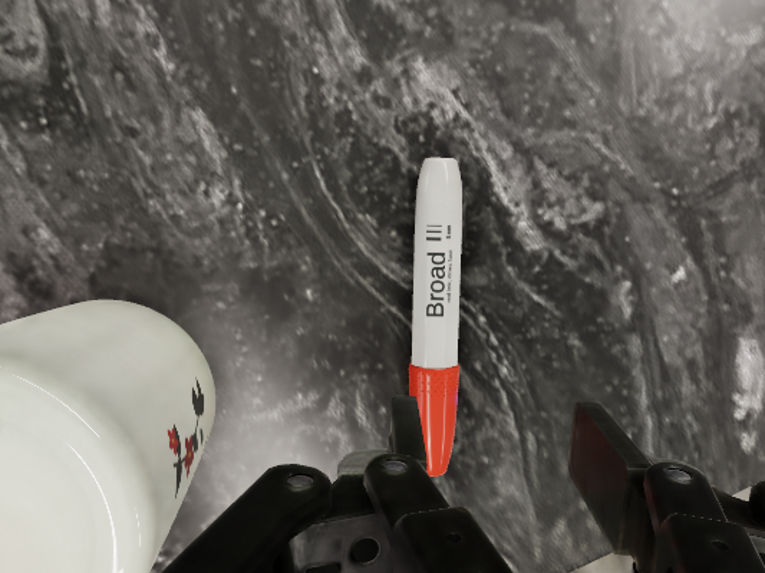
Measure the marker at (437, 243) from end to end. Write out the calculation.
True size ≈ 8.8 cm
Edges: (434, 368), (440, 158)
Size in the image = √((440 − 434)² + (368 − 158)²) = 210 px
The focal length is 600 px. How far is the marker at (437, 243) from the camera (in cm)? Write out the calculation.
Distance from the camera = focal length × true size ÷ size in the image = 600 × 8.8 ÷ 210 = 25.1 cm
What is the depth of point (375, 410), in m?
0.274
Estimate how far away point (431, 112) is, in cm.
25.2
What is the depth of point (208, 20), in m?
0.241
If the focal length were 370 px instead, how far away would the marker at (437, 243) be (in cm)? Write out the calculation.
Distance from the camera = focal length × true size ÷ size in the image = 370 × 8.8 ÷ 210 = 15.5 cm
